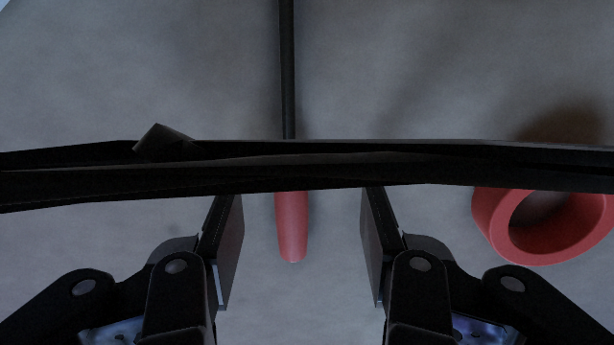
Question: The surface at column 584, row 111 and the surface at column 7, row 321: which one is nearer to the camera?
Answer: The surface at column 7, row 321 is closer.

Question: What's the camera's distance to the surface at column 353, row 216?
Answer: Around 149 mm.

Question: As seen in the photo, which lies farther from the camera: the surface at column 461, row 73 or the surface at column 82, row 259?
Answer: The surface at column 82, row 259, by depth.

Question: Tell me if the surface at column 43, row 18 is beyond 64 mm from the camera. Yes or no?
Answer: Yes

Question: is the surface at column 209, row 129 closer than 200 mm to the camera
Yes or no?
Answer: Yes

